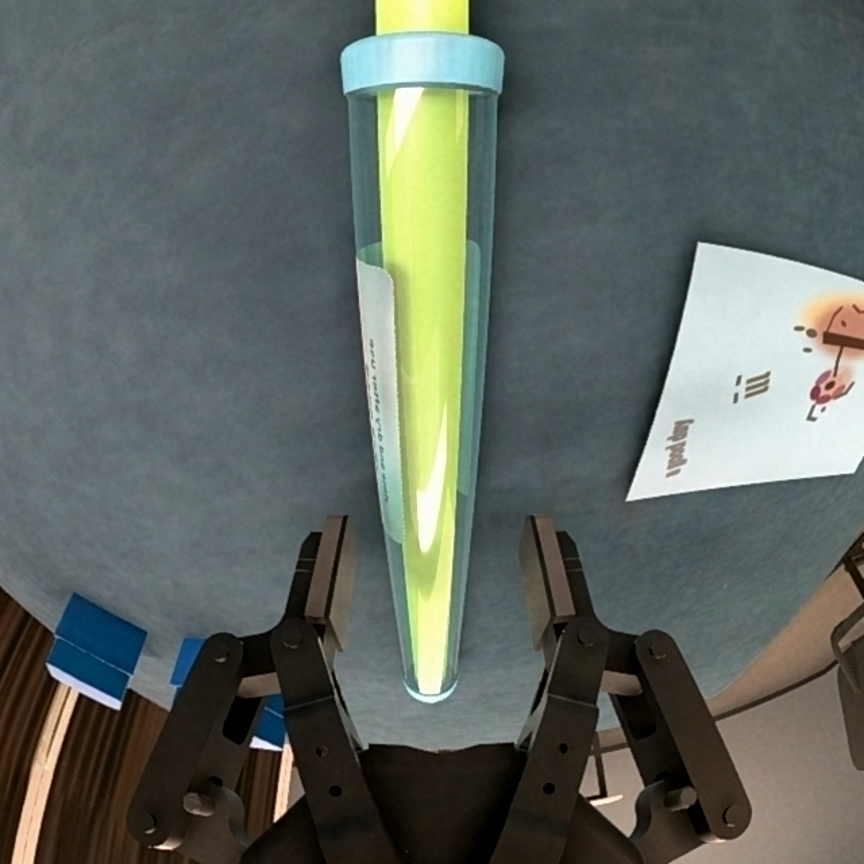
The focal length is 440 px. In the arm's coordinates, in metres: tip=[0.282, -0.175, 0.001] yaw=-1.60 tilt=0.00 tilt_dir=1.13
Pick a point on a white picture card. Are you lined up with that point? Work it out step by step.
White picture card: pixel (740, 365)
Going straight down, the gripper lands at: (438, 507)
Error right in the picture ≈ 0.095 m
Error up in the picture ≈ 0.055 m
Picture right, in the arm's axes = (cos(yaw), sin(yaw)) = (cos(-1.60), sin(-1.60)) = (-0.029, -1.000)
Picture up, in the arm's axes = (-sin(yaw), cos(yaw)) = (1.000, -0.029)
Move = error right × picture right + error up × picture up = 0.095 × (-0.029, -1.000) + 0.055 × (1.000, -0.029) = (0.052, -0.097) m
New position = tip + move = (0.282, -0.175) + (0.052, -0.097) = (0.334, -0.272) m
Distance to move = √(0.052² + (-0.097)²) = 0.110 m
Lined up (within 0.02 m)? 0.110 ≥ 0.02, so no
